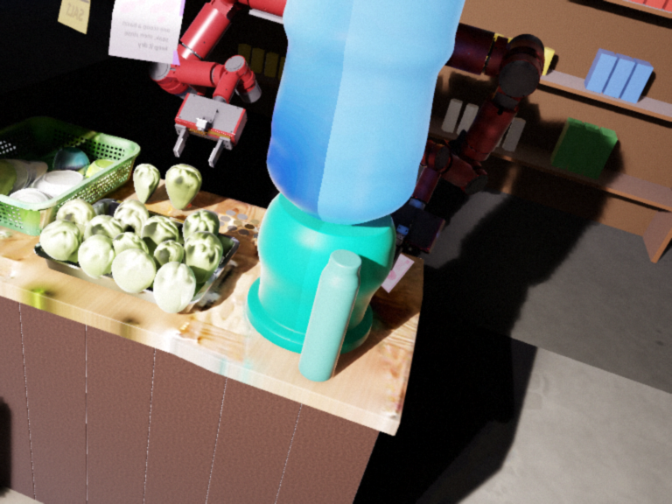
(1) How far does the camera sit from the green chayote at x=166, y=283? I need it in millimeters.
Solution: Roughly 1029 millimeters
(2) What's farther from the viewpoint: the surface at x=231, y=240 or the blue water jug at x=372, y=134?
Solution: The surface at x=231, y=240
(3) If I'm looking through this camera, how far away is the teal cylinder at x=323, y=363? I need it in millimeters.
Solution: Roughly 1012 millimeters
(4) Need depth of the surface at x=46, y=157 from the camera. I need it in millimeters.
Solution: Roughly 1493 millimeters
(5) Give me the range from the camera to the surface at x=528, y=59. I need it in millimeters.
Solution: Roughly 1380 millimeters
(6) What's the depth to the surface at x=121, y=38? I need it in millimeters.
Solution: Roughly 1013 millimeters
